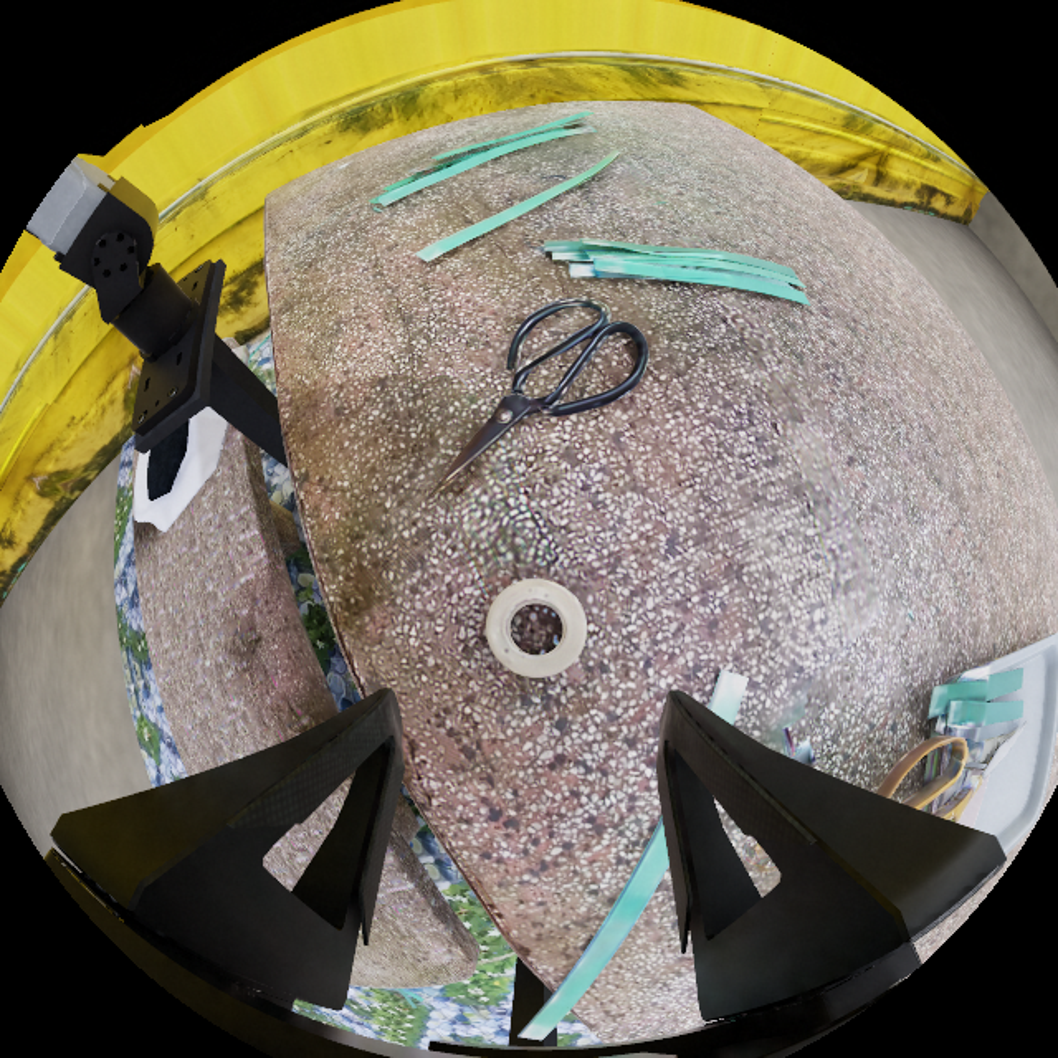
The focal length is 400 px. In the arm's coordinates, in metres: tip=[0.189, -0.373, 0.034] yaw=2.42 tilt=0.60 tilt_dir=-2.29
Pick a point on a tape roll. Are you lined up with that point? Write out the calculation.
Tape roll: at (559, 655)
Where the gripper would land if lowered vertically: (533, 680)
Offset right in the picture ≈ 0.011 m
Offset up in the picture ≈ 0.012 m
Picture right, in the arm's axes = (cos(yaw), sin(yaw)) = (cos(2.42), sin(2.42)) = (-0.751, 0.661)
Picture up, in the arm's axes = (-sin(yaw), cos(yaw)) = (-0.661, -0.751)
Move = offset right × picture right + offset up × picture up = 0.011 × (-0.751, 0.661) + 0.012 × (-0.661, -0.751) = (-0.016, -0.002) m
New position = tip + move = (0.189, -0.373) + (-0.016, -0.002) = (0.173, -0.375) m
Length of the move = √((-0.016)² + (-0.002)²) = 0.016 m
Lined up (within 0.02 m)? 0.016 < 0.02, so yes
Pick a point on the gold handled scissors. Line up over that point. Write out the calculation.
Gold handled scissors: at (898, 774)
Where the gripper would land if lowered vertically: (533, 680)
Offset right in the picture ≈ 0.207 m
Offset up in the picture ≈ -0.078 m
Picture right, in the arm's axes = (cos(yaw), sin(yaw)) = (cos(2.42), sin(2.42)) = (-0.751, 0.661)
Picture up, in the arm's axes = (-sin(yaw), cos(yaw)) = (-0.661, -0.751)
Move = offset right × picture right + offset up × picture up = 0.207 × (-0.751, 0.661) + (-0.078) × (-0.661, -0.751) = (-0.104, 0.195) m
New position = tip + move = (0.189, -0.373) + (-0.104, 0.195) = (0.085, -0.178) m
Length of the move = √((-0.104)² + 0.195²) = 0.221 m
Lined up before the move (within 0.02 m)? 0.221 ≥ 0.02, so no
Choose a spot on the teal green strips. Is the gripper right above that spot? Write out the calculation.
Teal green strips: at (638, 270)
Where the gripper would land if lowered vertically: (533, 680)
Offset right in the picture ≈ 0.073 m
Offset up in the picture ≈ 0.257 m
Picture right, in the arm's axes = (cos(yaw), sin(yaw)) = (cos(2.42), sin(2.42)) = (-0.751, 0.661)
Picture up, in the arm's axes = (-sin(yaw), cos(yaw)) = (-0.661, -0.751)
Move = offset right × picture right + offset up × picture up = 0.073 × (-0.751, 0.661) + 0.257 × (-0.661, -0.751) = (-0.225, -0.145) m
New position = tip + move = (0.189, -0.373) + (-0.225, -0.145) = (-0.036, -0.518) m
Length of the move = √((-0.225)² + (-0.145)²) = 0.268 m
Lined up (within 0.02 m)? 0.268 ≥ 0.02, so no
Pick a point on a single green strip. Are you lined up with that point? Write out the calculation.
Single green strip: at (435, 250)
Where the gripper would land if lowered vertically: (533, 680)
Offset right in the picture ≈ -0.073 m
Offset up in the picture ≈ 0.282 m
Picture right, in the arm's axes = (cos(yaw), sin(yaw)) = (cos(2.42), sin(2.42)) = (-0.751, 0.661)
Picture up, in the arm's axes = (-sin(yaw), cos(yaw)) = (-0.661, -0.751)
Move = offset right × picture right + offset up × picture up = -0.073 × (-0.751, 0.661) + 0.282 × (-0.661, -0.751) = (-0.132, -0.260) m
New position = tip + move = (0.189, -0.373) + (-0.132, -0.260) = (0.057, -0.633) m
Length of the move = √((-0.132)² + (-0.260)²) = 0.292 m
Lined up (within 0.02 m)? 0.292 ≥ 0.02, so no
